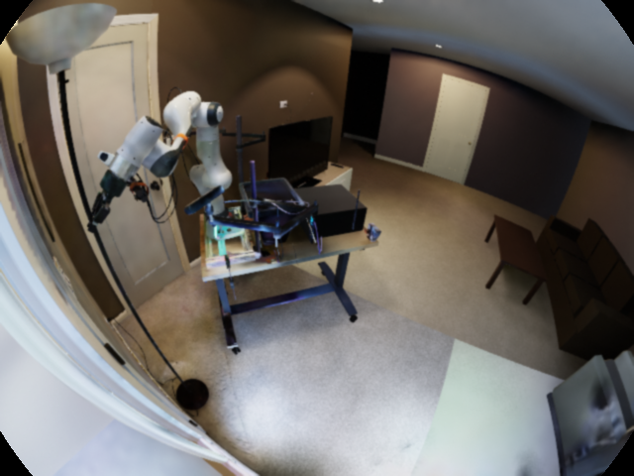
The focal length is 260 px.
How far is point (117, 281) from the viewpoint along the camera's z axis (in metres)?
0.644

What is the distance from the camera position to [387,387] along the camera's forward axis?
1438 mm

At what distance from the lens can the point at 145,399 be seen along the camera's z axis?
48.2 cm

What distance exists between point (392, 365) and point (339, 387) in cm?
41.5

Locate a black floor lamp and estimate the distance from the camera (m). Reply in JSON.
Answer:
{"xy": [83, 194], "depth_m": 0.461}

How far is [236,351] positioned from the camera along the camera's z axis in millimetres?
1532

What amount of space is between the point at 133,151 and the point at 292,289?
174.1cm

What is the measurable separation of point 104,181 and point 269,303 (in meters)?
1.493

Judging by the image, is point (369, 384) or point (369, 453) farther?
point (369, 384)

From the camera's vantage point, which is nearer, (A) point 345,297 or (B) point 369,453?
(B) point 369,453

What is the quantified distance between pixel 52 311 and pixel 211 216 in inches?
24.29

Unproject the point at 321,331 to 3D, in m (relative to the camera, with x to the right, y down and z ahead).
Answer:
(0.033, 0.684, 1.783)

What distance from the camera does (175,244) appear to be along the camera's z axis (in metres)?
1.928

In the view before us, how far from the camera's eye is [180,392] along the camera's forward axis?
1.225m

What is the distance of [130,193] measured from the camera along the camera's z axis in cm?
140.8

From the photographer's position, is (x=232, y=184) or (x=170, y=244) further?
(x=232, y=184)

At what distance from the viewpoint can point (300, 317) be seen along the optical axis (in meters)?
1.871

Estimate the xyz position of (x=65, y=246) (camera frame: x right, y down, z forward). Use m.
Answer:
(-1.566, 0.053, 1.044)
